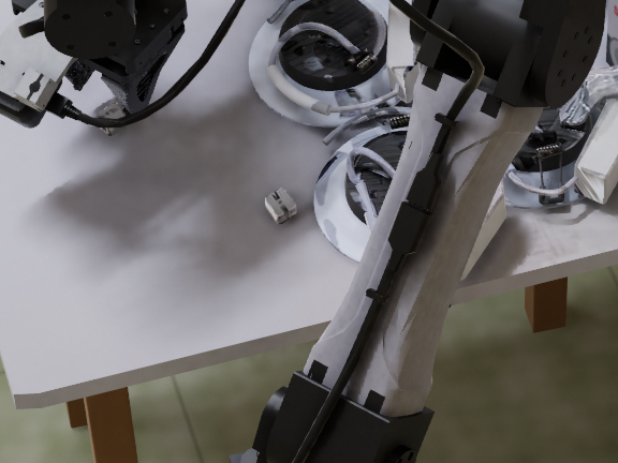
distance camera the surface at x=219, y=270
Use a full sentence.
The distance between the camera and the surface at x=219, y=270 comes out to 2.09 m.
Let me check the distance from the small grey block at x=288, y=208 to the surface at x=97, y=263. Use a full sentence.
The small grey block at x=288, y=208 and the surface at x=97, y=263 sit about 0.13 m from each other.
Camera-wise, the surface at x=97, y=263 or the surface at x=327, y=334, which is closer? Use a full sentence.
Between the surface at x=327, y=334 and the surface at x=97, y=263, the nearer to the camera turns out to be the surface at x=327, y=334.
In terms of distance to the camera, which is greater: the small grey block at x=288, y=208 or the surface at x=403, y=249? Use a full sentence.
Between the small grey block at x=288, y=208 and the surface at x=403, y=249, the one lying at greater depth is the small grey block at x=288, y=208.
How far does the camera sit from the surface at x=261, y=71? Use a full sentence.
The z-distance from the camera to the surface at x=261, y=71 is 2.19 m.
The surface at x=327, y=334 from the surface at x=261, y=71, distance? Use a full sentence.
The 3D distance between the surface at x=327, y=334 and the surface at x=261, y=71 comes to 0.42 m.
